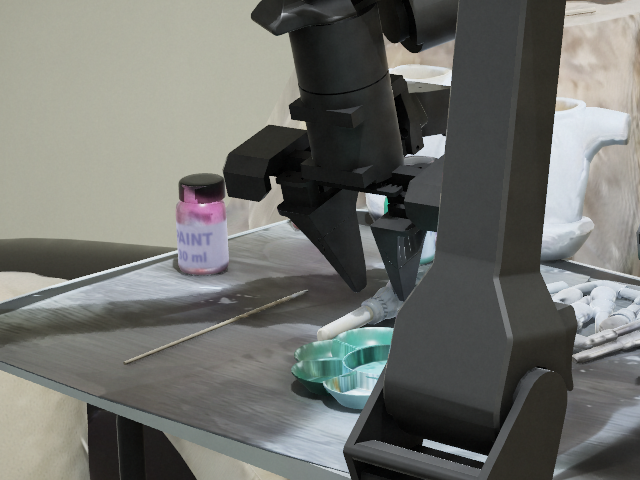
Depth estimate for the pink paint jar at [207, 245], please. Around 1.70 metres
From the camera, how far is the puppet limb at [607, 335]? Around 1.52 metres
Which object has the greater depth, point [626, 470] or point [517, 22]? Point [626, 470]
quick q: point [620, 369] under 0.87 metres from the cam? Nope
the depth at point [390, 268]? Around 1.56 metres
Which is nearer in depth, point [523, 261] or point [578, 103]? Point [523, 261]
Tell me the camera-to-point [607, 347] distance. Around 1.52 metres
